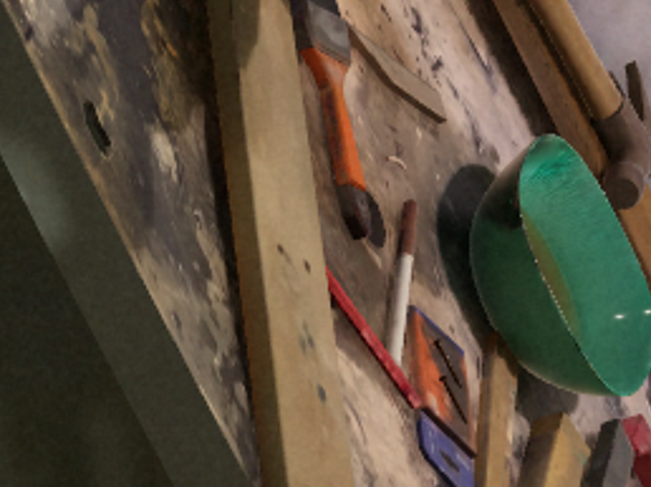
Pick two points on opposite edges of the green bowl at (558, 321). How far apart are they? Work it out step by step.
Real size ≈ 16.7 cm
Opposite edges: (503, 169), (616, 396)
Size in the image = √((616 - 503)² + (396 - 169)²) = 254 px
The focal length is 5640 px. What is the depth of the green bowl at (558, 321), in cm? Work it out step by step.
Distance from the camera = focal length · real size / size in the image = 5640 · 16.7 / 254 = 370.8 cm
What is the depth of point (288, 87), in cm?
337.0
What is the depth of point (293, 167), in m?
3.334
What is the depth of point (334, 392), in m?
3.274
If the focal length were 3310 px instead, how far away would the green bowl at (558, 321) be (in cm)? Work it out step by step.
Distance from the camera = focal length · real size / size in the image = 3310 · 16.7 / 254 = 217.6 cm
